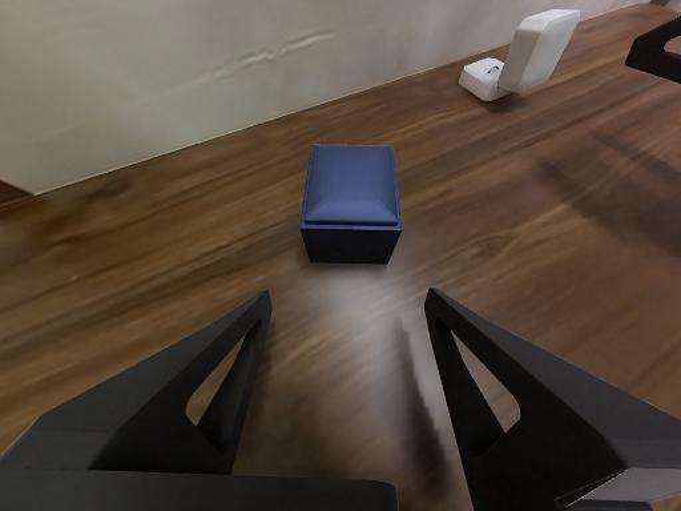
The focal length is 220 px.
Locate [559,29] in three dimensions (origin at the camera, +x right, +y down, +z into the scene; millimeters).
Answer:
(189, -195, 193)

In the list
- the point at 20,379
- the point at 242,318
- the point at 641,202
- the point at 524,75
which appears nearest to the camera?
the point at 242,318

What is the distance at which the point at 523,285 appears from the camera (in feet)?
0.519

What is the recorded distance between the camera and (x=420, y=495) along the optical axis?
111mm

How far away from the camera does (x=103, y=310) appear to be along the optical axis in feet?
0.506

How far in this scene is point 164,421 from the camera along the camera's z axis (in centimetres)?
5.2

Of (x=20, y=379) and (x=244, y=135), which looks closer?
(x=20, y=379)

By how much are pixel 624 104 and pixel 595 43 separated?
0.483 ft

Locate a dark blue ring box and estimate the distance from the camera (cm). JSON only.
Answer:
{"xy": [354, 184], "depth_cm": 12.9}

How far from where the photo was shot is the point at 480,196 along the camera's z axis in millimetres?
194

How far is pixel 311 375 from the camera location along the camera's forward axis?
0.135 metres

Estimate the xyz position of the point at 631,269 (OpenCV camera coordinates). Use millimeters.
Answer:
(211, 10, 163)

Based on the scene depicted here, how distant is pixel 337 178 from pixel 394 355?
0.113 metres

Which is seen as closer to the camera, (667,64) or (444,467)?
(444,467)

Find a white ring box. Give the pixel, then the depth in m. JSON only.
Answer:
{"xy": [524, 60], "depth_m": 0.206}

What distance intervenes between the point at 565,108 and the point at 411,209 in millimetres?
234

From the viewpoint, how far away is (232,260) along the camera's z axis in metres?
0.170

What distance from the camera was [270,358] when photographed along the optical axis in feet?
0.457

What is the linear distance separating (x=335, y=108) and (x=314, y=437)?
296 millimetres
